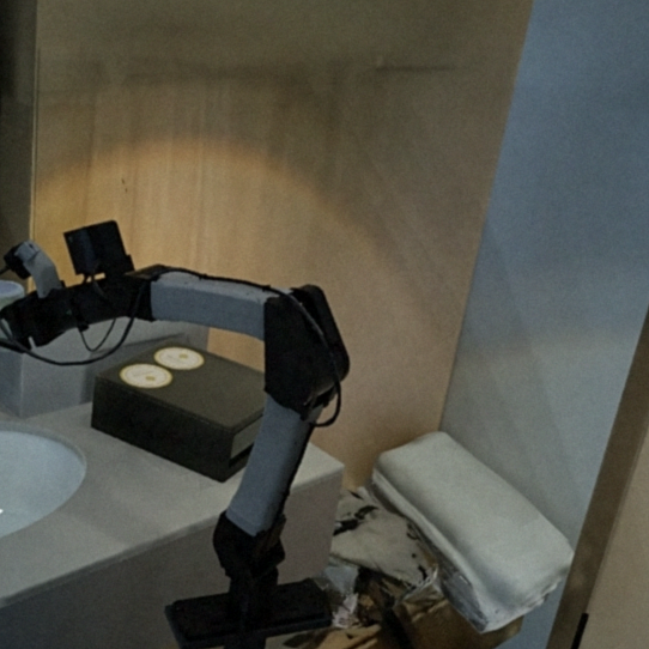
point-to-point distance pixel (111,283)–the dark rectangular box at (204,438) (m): 0.30
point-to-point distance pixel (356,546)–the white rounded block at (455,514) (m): 0.25
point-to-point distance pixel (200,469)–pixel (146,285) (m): 0.36
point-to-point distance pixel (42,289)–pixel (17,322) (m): 0.06
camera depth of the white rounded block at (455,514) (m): 2.08
